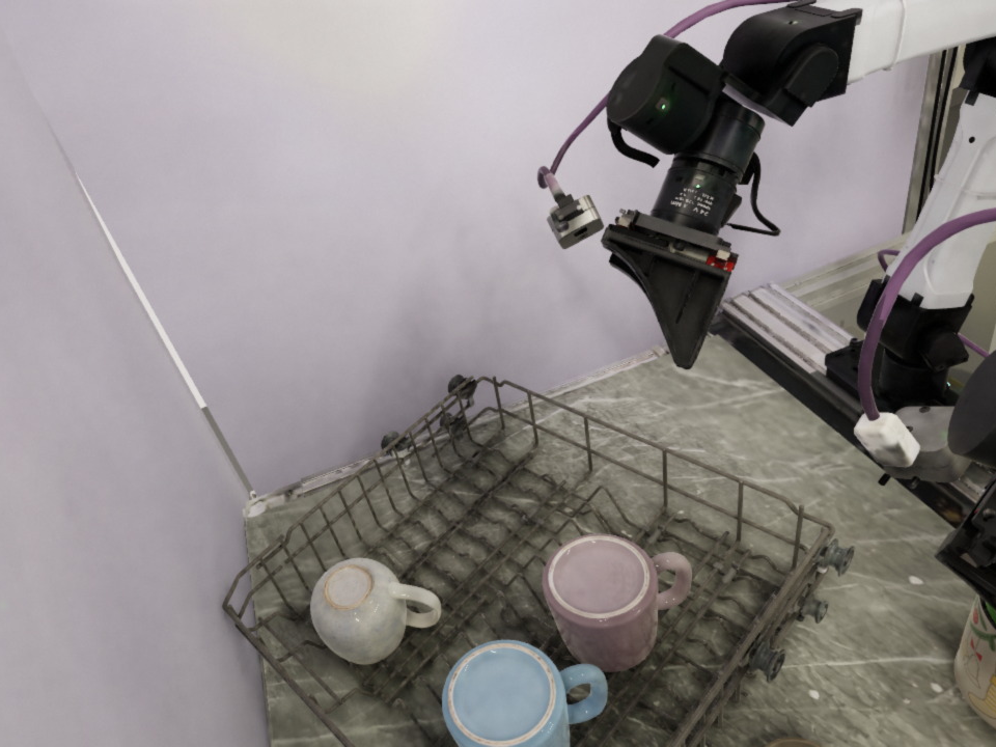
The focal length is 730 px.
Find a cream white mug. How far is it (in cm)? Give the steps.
Pixel: (356, 598)
Edge pixels: (316, 584), (403, 634)
Size in the image = √((403 − 316)² + (634 − 584)²) = 100 px
Actual size ≈ 10.3 cm
Depth = focal length × actual size ÷ size in the image = 730 × 10.3 ÷ 100 = 75.2 cm
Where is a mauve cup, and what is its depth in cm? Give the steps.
Pixel: (591, 608)
Edge pixels: (542, 584), (657, 617)
Size in the image = √((657 − 542)² + (617 − 584)²) = 120 px
Actual size ≈ 10.4 cm
Depth = focal length × actual size ÷ size in the image = 730 × 10.4 ÷ 120 = 63.3 cm
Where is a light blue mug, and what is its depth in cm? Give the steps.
Pixel: (485, 679)
Edge pixels: (443, 693), (607, 693)
Size in the image = 607 − 443 = 164 px
Actual size ≈ 14.1 cm
Depth = focal length × actual size ÷ size in the image = 730 × 14.1 ÷ 164 = 62.8 cm
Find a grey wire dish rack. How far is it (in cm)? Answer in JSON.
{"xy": [745, 652], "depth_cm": 58.6}
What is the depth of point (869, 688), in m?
0.629
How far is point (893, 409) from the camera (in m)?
0.818
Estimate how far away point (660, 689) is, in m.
0.674
